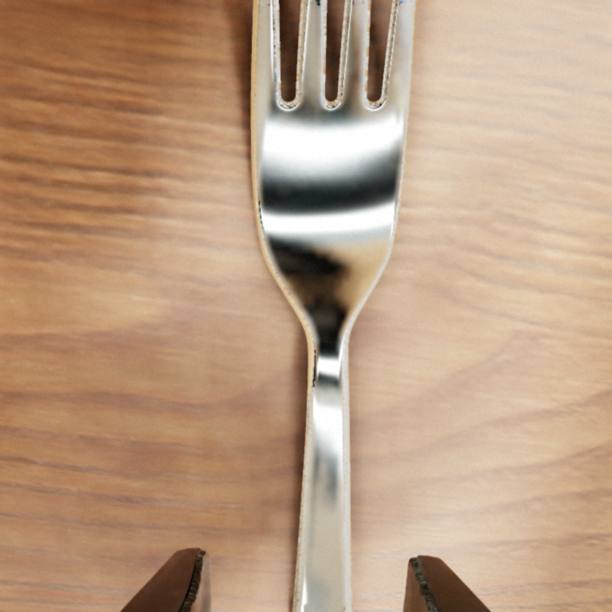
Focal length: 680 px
Point 57,102 is it farther from camera than point 240,535? Answer yes or no.
=> No
How big is the depth gap between point 511,471 and point 66,29? Tell me briefly.
=> Close to 0.033 m.
Depth to point 266,559, please. Tell me briefly.
=> Roughly 0.144 m.
Is the silver metal fork seen at 316,209 in excess of 0.3 m from the lens? Answer yes or no.
=> No
Tell me the distance between point 57,102 and the silver metal fork seen at 316,209. Tell me briefly.
=> ~0.046 m
Using depth, how far is point 511,471 from point 314,311? Tell me briefly.
=> Estimated: 0.056 m.
